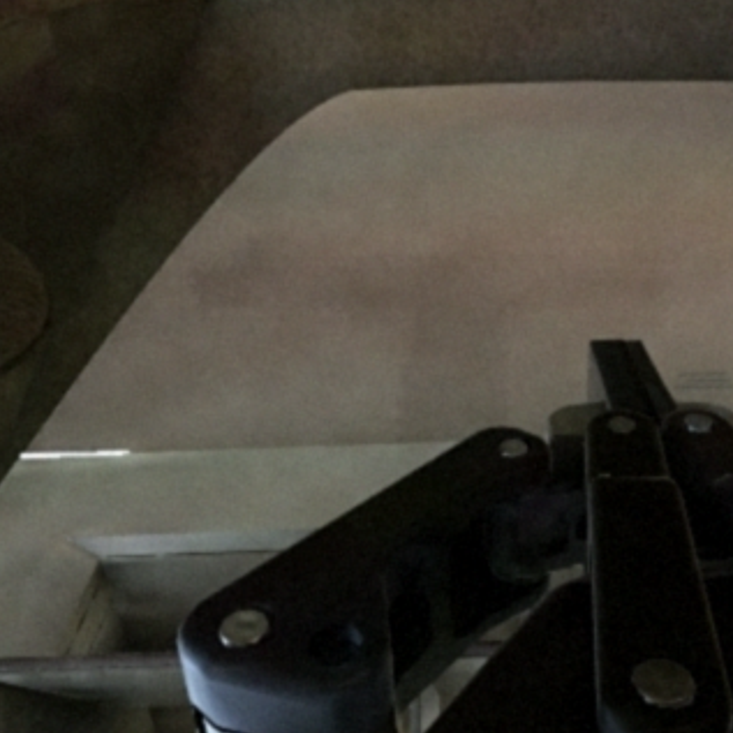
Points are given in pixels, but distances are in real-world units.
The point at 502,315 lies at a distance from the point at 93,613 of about 15.9cm.
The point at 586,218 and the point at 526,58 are 49.3cm apart.
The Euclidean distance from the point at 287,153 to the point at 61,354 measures 63.9cm.
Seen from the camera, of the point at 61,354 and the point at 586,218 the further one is the point at 61,354.
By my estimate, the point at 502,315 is 28.3cm from the camera.
